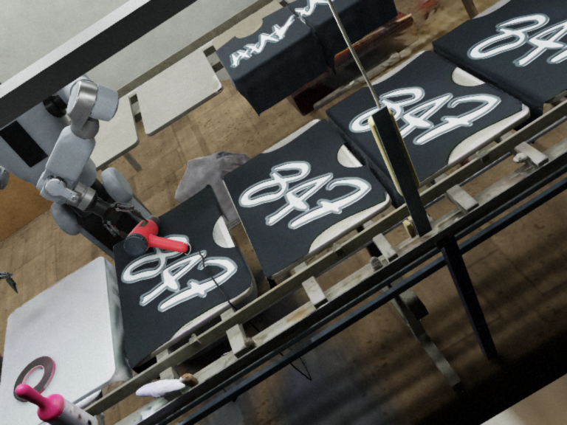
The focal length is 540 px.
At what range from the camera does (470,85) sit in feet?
5.456

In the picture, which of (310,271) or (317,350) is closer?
(310,271)

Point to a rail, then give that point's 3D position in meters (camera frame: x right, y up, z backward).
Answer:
(260, 305), at (-0.062, -0.247, -1.447)

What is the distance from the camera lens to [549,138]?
2.427m

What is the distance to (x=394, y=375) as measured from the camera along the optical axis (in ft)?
6.556

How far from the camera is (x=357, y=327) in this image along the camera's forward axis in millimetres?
2208

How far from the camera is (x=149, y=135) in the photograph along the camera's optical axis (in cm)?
243.8

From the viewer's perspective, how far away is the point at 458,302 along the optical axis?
208.5cm

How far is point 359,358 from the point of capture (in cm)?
211.2

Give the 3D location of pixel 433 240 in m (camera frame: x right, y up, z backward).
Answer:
(0.385, -0.073, -1.389)

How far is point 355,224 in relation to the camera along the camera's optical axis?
1.488 m

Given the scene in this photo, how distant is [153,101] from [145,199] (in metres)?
1.113

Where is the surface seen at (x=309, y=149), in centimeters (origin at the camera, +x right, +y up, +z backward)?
(8.7, 21.0, -180.7)

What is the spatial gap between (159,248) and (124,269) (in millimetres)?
138

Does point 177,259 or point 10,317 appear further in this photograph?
point 10,317

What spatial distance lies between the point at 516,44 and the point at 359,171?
25.45 inches

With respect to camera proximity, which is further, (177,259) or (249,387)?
(177,259)

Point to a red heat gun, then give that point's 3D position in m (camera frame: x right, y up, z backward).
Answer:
(145, 229), at (-0.444, -0.056, -1.737)

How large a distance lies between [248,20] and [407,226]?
180.3 centimetres
